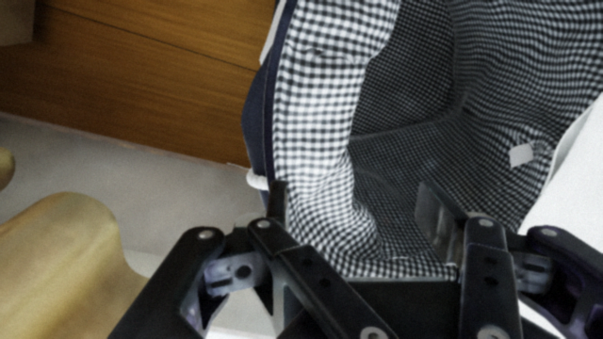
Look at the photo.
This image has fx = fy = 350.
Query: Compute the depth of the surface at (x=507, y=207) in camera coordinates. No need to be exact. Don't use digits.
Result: sixteen inches
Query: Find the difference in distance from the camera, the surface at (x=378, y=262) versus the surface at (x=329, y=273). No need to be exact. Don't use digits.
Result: ten inches
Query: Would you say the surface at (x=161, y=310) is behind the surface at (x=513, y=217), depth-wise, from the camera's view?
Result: no
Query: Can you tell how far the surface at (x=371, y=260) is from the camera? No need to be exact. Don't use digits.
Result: thirteen inches
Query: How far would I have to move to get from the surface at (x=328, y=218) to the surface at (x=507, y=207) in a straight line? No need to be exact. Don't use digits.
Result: nine inches
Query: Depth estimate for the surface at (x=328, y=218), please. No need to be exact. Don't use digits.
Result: thirteen inches
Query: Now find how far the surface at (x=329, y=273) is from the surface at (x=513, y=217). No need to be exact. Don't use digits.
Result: fourteen inches
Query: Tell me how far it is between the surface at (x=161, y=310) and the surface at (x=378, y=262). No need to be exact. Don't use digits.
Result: eleven inches
